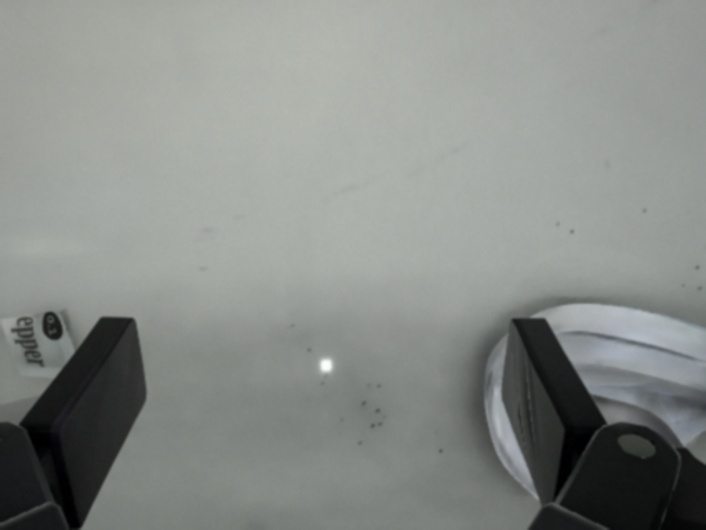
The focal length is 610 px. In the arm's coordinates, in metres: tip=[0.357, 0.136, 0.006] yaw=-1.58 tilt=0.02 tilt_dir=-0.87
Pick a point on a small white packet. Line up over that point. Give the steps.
Small white packet: at (44, 340)
Where the gripper would land: (331, 232)
Error right in the image: about -0.101 m
Error up in the image: about -0.038 m
Image right, in the arm's axes = (cos(yaw), sin(yaw)) = (cos(-1.58), sin(-1.58)) = (-0.009, -1.000)
Image up, in the arm's axes = (-sin(yaw), cos(yaw)) = (1.000, -0.009)
Move = error right * image right + error up * image up = -0.101 * (-0.009, -1.000) + (-0.038) * (1.000, -0.009) = (-0.037, 0.101) m
New position = tip + move = (0.357, 0.136) + (-0.037, 0.101) = (0.320, 0.237) m
Length of the move = sqrt((-0.037)^2 + 0.101^2) = 0.108 m
Already lined up (within 0.02 m)? 0.108 >= 0.02, so no
